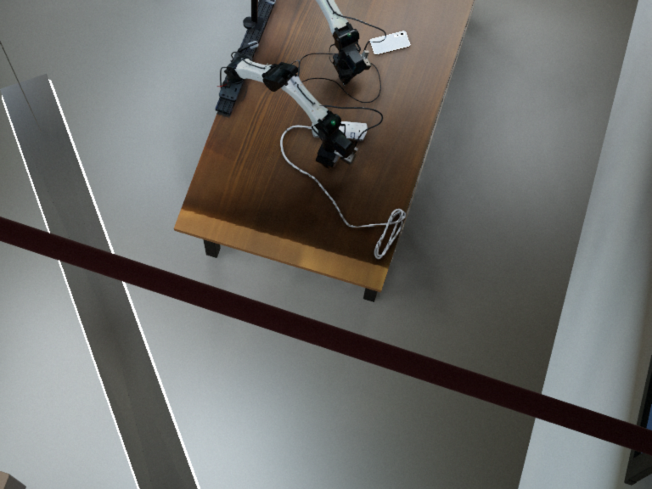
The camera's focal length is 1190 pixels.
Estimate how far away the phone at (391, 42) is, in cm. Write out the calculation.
True size ~ 14.8 cm
Edges: (371, 47), (408, 38)
Size in the image = sqrt((408 - 371)**2 + (47 - 38)**2) = 38 px
Depth = focal length * true size / size in the image = 1190 * 14.8 / 38 = 463.5 cm
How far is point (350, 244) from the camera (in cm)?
433.5
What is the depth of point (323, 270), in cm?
429.8
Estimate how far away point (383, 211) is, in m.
4.382
